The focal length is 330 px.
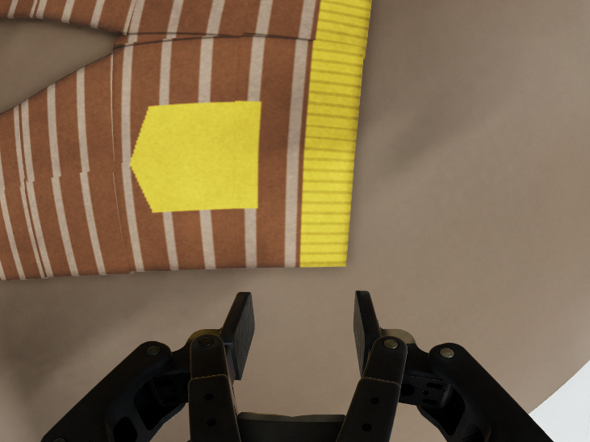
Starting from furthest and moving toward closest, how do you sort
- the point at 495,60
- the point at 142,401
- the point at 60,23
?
the point at 495,60 → the point at 60,23 → the point at 142,401

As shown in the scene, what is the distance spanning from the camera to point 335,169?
0.204 metres

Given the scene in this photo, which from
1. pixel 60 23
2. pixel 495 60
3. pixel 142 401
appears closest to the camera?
pixel 142 401

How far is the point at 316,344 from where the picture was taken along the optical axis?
246 millimetres

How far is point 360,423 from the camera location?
0.064 m

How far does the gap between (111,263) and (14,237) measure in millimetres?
95

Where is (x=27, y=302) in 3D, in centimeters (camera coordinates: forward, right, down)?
(21.2, -23.4, 6.3)

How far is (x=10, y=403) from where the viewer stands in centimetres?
24.0

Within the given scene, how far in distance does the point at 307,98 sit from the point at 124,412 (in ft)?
0.601

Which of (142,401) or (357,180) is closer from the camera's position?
(142,401)

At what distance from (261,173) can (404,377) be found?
0.146m

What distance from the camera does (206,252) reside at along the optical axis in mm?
211

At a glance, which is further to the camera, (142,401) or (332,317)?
(332,317)

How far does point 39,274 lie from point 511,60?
0.404 metres

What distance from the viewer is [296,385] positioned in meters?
0.256

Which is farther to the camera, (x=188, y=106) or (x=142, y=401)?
(x=188, y=106)

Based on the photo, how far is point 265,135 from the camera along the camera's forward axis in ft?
0.639

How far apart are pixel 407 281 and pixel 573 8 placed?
31.2 centimetres

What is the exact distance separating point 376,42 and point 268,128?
0.092 meters

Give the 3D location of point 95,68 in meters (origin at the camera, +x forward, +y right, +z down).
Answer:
(0.170, -0.130, -0.101)

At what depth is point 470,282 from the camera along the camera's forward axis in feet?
0.803

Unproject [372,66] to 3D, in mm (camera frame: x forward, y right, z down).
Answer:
(193, 48, -101)

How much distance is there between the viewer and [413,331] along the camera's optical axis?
252mm
